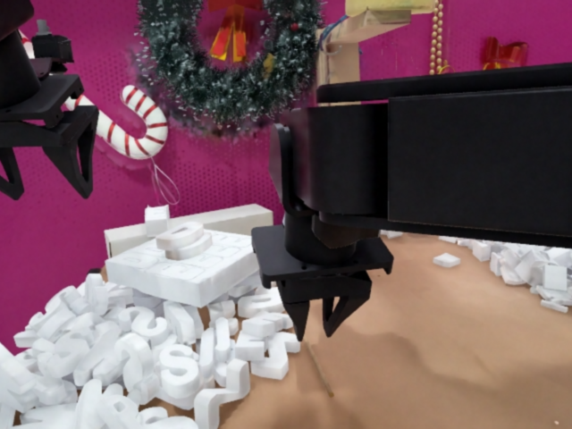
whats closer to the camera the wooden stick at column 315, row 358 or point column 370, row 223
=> point column 370, row 223
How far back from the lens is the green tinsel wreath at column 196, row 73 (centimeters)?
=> 75.9 cm
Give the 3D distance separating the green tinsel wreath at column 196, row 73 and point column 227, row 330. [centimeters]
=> 47.7 cm
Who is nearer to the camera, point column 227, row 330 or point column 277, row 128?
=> point column 277, row 128
